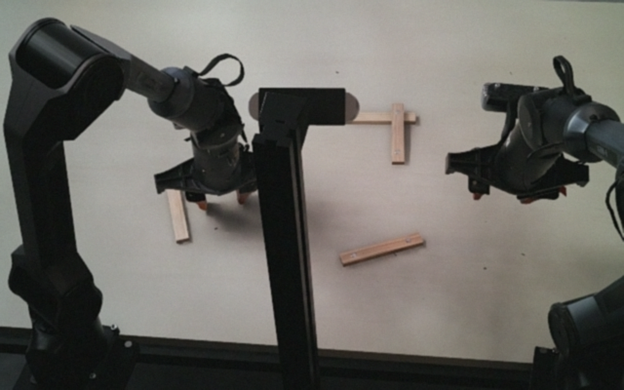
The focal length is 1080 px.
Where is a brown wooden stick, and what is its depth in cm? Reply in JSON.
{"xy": [393, 245], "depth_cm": 140.3}
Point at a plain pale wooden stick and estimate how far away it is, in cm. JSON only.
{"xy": [173, 199], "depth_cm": 147.8}
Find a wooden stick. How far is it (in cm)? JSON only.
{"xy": [396, 158], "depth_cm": 150.8}
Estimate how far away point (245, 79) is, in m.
1.65
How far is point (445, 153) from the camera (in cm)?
152.0
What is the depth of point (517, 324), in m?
1.32
